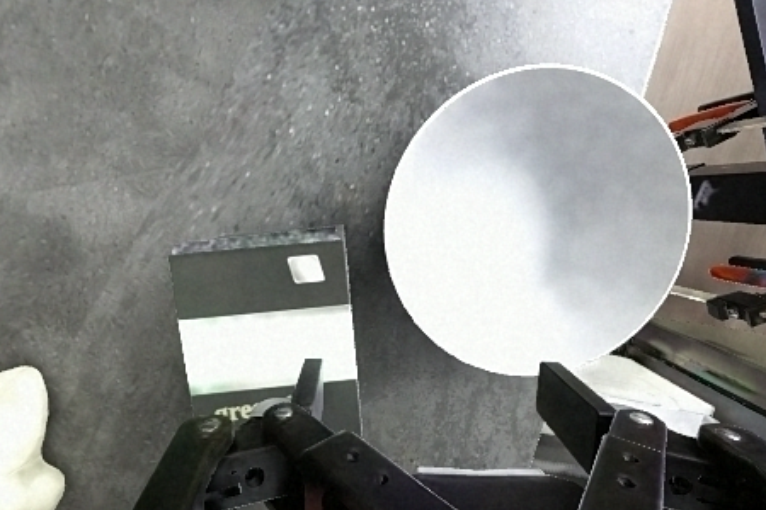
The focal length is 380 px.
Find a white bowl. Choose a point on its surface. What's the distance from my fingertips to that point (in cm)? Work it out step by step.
Where the fingertips would meet: at (425, 368), depth ~ 16.5 cm
White bowl: at (548, 208), depth ~ 27.3 cm
Forward = object depth - fingertip depth = 27.3 - 16.5 = 10.8 cm
Right of the fingertips ~ 10.8 cm
Down from the fingertips ~ -8.0 cm
Total distance = sqrt(forward**2 + right**2 + down**2) = sqrt(10.8**2 + 10.8**2 + (-8.0)**2) = 17.2 cm
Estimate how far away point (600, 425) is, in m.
0.12
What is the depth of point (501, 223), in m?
0.27
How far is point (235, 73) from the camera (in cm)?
25.5
